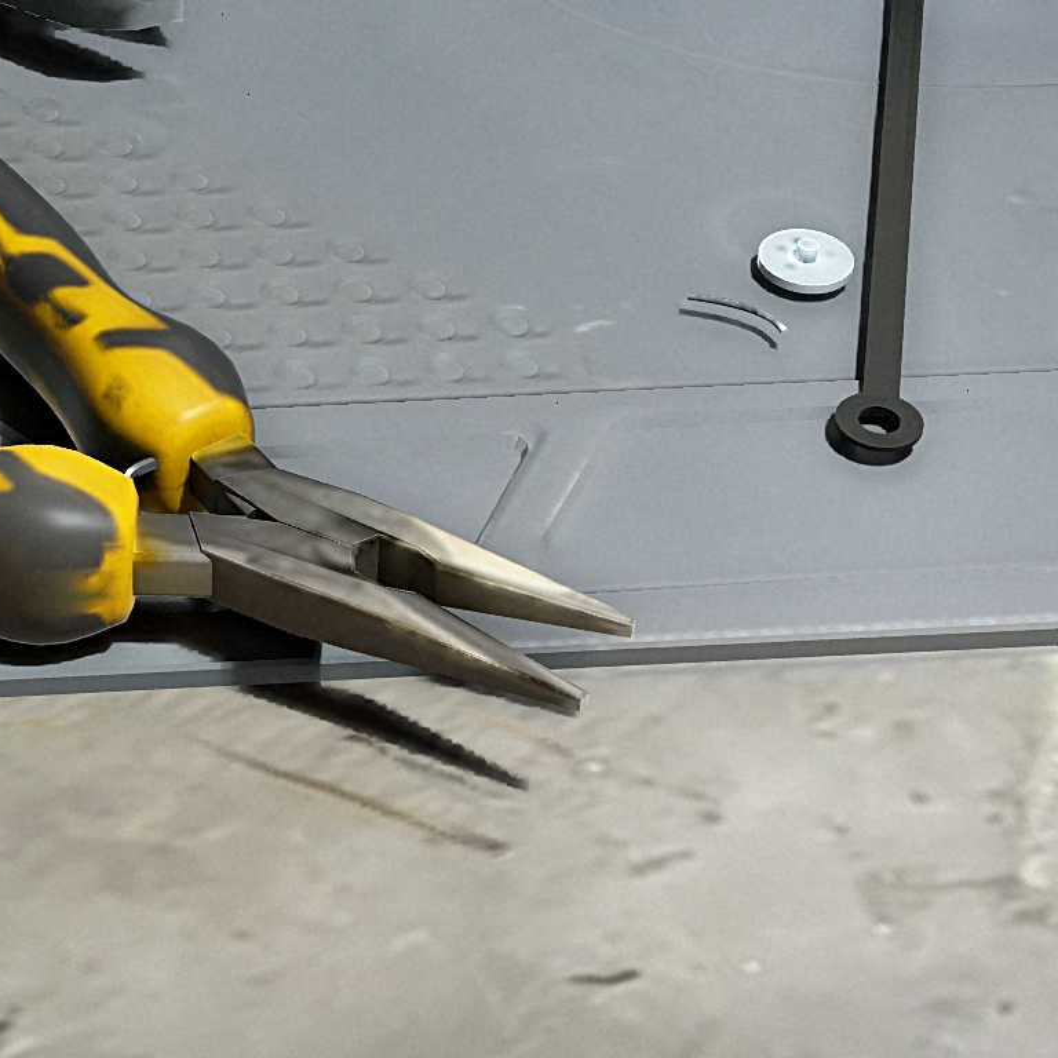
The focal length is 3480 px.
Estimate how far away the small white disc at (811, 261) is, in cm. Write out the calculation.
Real size ≈ 1.1 cm
Opposite edges: (757, 261), (853, 261)
Apparent size = 853 - 757 = 96 px
Distance = focal length × real size / apparent size = 3480 × 1.1 / 96 = 39.9 cm
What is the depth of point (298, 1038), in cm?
31.9
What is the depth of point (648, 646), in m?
0.36
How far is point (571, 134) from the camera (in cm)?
43.2
